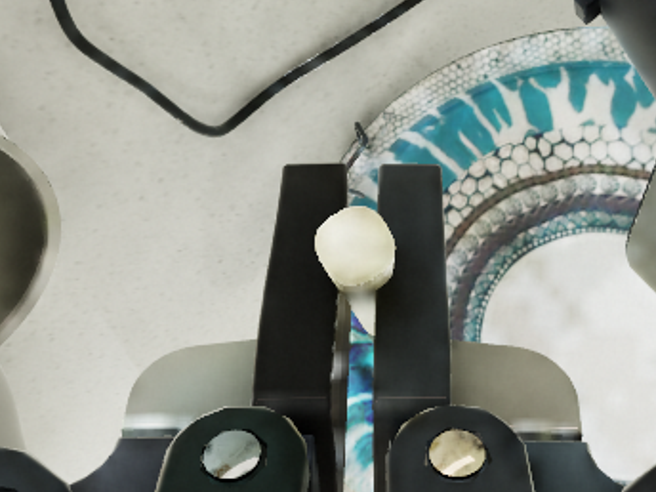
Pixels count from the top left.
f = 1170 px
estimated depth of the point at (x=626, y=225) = 72.1 cm
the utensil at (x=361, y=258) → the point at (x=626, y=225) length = 65.1 cm
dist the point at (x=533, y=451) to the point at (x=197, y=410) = 3.0 cm
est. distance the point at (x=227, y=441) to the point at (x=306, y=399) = 1.0 cm
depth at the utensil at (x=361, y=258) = 9.7 cm
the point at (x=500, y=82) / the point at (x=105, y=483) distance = 64.5 cm
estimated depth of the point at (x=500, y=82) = 72.3 cm
